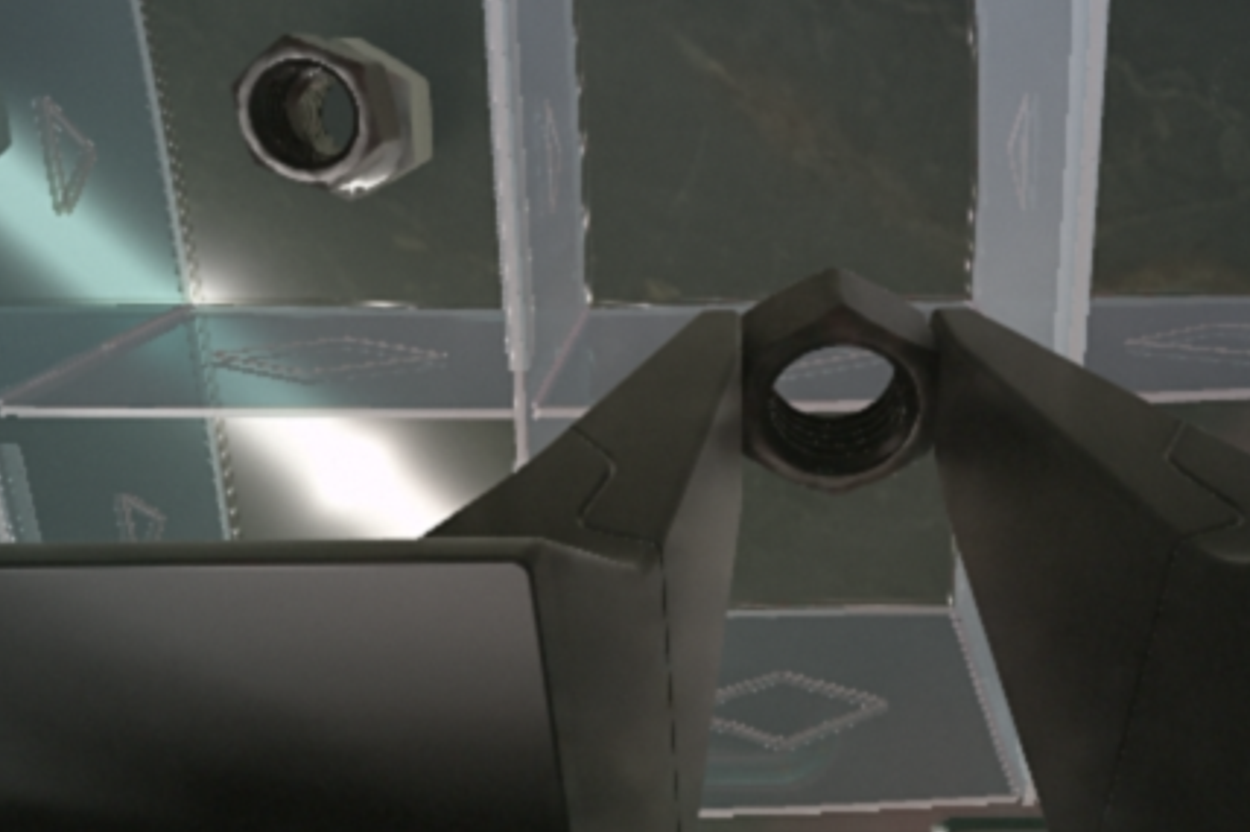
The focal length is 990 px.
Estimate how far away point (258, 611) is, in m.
0.04
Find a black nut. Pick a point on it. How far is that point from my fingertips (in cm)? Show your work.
Where the fingertips would meet: pixel (816, 355), depth ≈ 11.0 cm
Black nut: pixel (845, 453), depth ≈ 10.9 cm
Forward = object depth − fingertip depth = 10.9 − 11.0 = -0.1 cm
Right of the fingertips ≈ 0.3 cm
Down from the fingertips ≈ 1.1 cm
Total distance = √(forward² + right² + down²) = √((-0.1)² + 0.3² + 1.1²) = 1.1 cm
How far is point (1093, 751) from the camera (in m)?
0.07
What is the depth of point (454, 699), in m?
0.04
